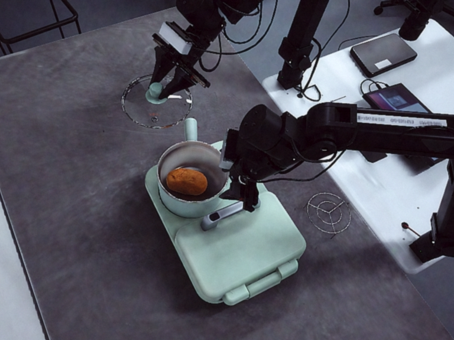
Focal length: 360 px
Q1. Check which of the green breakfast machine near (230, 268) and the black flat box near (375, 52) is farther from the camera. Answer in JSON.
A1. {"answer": "black flat box"}

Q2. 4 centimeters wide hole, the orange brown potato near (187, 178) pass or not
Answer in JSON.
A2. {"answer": false}

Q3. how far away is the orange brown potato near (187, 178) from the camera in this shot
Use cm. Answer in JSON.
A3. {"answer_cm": 81.7}

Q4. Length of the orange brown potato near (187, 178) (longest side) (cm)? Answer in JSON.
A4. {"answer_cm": 9.4}

